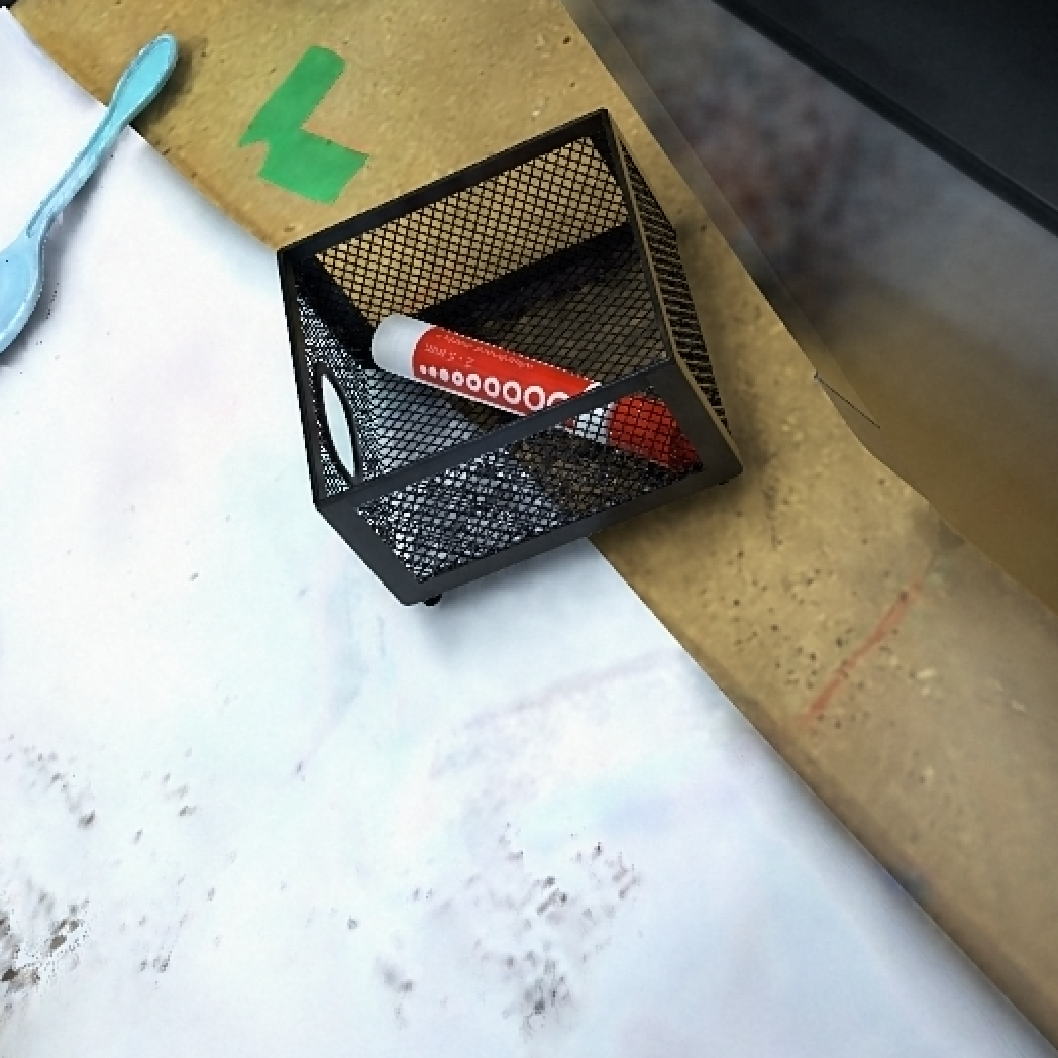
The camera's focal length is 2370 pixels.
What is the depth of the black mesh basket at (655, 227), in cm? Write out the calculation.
Actual span ≈ 12.2 cm
Edges: (305, 444), (688, 285)
Apparent span = sqrt((688 - 305)^2 + (444 - 285)^2) = 415 px
Distance from the camera = focal length * actual span / apparent span = 2370 * 12.2 / 415 = 69.7 cm
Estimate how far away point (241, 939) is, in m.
0.687
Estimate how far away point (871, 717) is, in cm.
63.5
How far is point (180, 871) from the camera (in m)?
0.708
